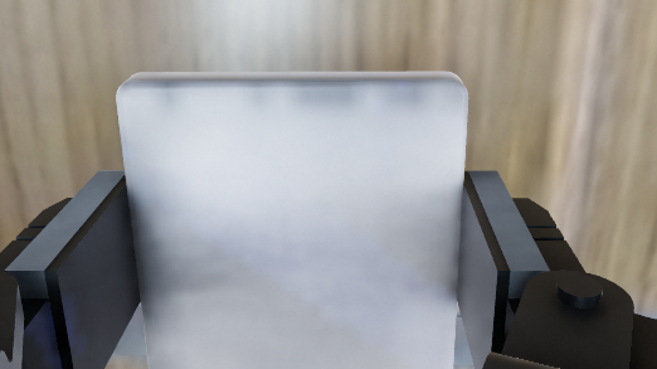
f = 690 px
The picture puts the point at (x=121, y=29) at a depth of 16.8 centimeters.
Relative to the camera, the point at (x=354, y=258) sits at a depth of 11.7 centimeters.
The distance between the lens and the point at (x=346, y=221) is 11.4 centimeters.
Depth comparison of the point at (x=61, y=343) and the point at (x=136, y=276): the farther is the point at (x=136, y=276).
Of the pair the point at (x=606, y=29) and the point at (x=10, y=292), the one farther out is the point at (x=606, y=29).
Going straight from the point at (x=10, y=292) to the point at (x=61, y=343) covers 1.4 centimeters.
